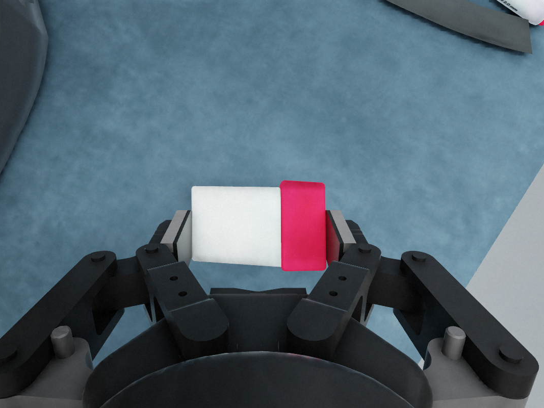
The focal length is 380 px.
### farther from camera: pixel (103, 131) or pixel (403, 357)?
pixel (103, 131)

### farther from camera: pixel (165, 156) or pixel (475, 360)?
pixel (165, 156)

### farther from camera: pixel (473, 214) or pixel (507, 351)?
pixel (473, 214)

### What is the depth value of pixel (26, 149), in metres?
roughly 0.266 m

